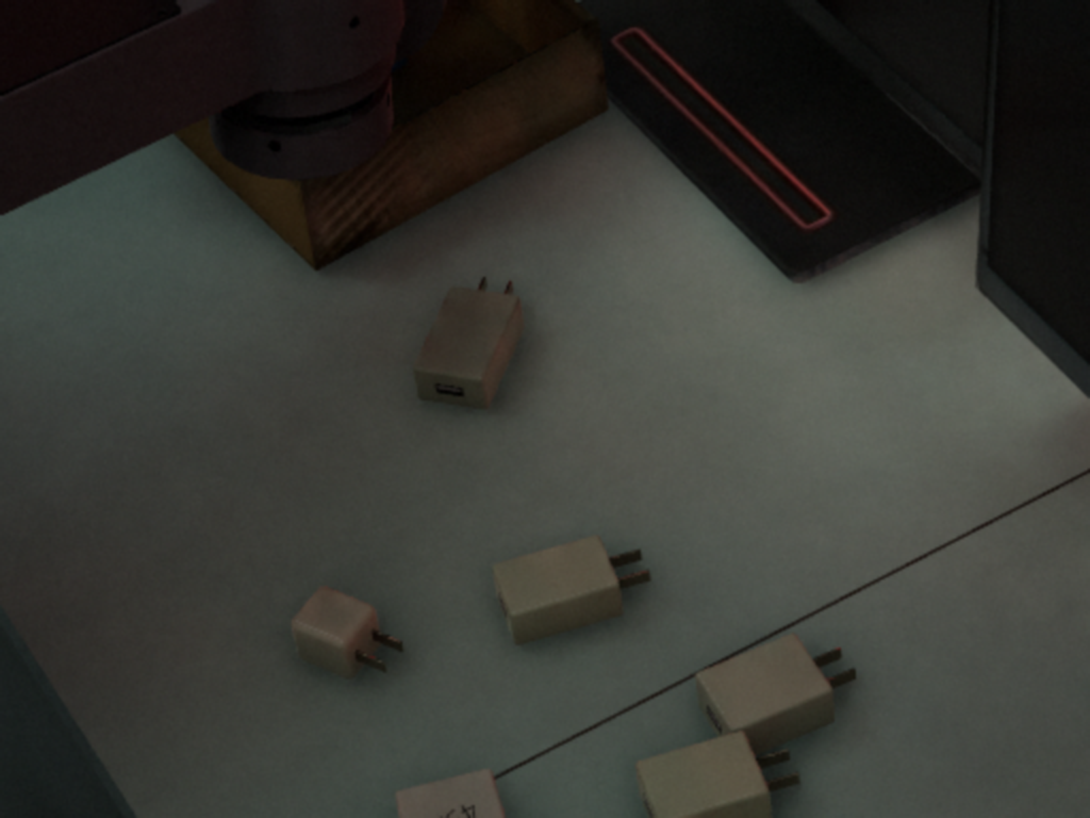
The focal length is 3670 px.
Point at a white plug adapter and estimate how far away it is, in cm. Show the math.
Position in the image: (680, 778)
Endpoints: (637, 774), (798, 774)
Size in the image = 798 - 637 = 161 px
Real size ~ 6.4 cm
Depth = focal length * real size / size in the image = 3670 * 6.4 / 161 = 145.9 cm
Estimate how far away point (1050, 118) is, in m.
1.402
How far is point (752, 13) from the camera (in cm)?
180.0
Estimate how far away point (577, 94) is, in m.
1.751
